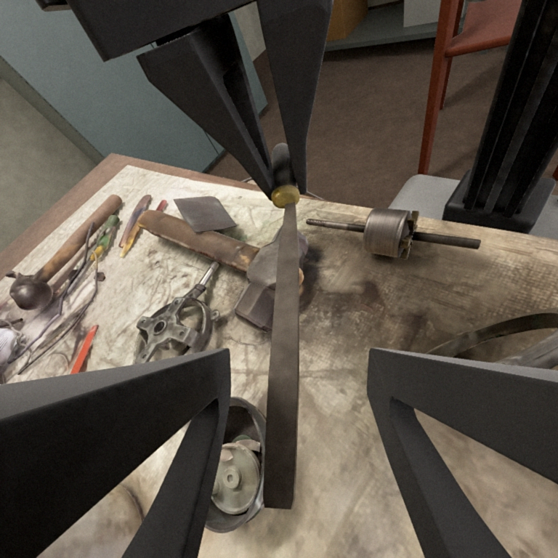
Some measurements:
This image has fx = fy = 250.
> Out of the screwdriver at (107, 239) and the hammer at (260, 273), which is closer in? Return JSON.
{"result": "hammer"}
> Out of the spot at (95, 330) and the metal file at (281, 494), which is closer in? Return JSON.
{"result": "metal file at (281, 494)"}
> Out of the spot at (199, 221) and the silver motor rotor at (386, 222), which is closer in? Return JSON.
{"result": "silver motor rotor at (386, 222)"}
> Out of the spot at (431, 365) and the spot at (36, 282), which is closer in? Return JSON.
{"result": "spot at (431, 365)"}
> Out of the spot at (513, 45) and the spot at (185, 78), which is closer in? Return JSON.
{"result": "spot at (185, 78)"}
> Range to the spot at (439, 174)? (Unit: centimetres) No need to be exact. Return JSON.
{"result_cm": 96}
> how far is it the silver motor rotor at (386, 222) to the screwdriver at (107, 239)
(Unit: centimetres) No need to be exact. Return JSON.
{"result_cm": 45}
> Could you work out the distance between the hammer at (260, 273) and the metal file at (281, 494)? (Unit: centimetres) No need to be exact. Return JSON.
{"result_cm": 19}
